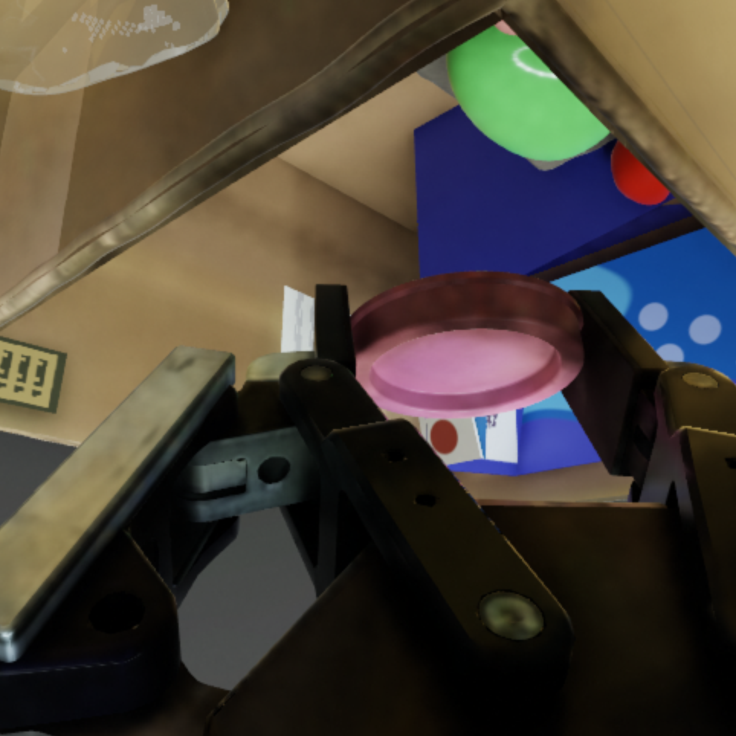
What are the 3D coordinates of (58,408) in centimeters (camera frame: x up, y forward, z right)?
(-2.1, 40.8, -17.0)

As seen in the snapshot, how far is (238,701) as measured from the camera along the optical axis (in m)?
0.07

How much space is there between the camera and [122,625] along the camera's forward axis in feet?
0.27

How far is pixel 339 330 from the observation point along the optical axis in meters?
0.14

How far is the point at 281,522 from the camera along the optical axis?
0.58 meters

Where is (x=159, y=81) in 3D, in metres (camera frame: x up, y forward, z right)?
(0.077, 0.199, -0.057)

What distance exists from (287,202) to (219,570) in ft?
0.92

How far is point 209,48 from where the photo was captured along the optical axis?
0.18 metres

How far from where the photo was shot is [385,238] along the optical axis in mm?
682

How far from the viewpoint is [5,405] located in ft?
1.26

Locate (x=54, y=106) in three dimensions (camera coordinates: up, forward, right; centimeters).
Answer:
(9.1, 25.4, -10.9)

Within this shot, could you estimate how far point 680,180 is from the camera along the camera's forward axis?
18.2 centimetres

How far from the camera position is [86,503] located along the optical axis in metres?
0.09
